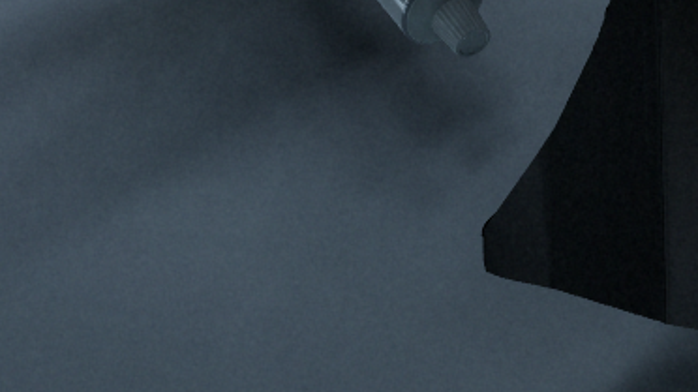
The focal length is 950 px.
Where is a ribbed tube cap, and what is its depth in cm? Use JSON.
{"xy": [458, 14], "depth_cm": 33.5}
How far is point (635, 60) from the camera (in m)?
0.183
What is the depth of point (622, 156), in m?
0.187
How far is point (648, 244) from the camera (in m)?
0.177
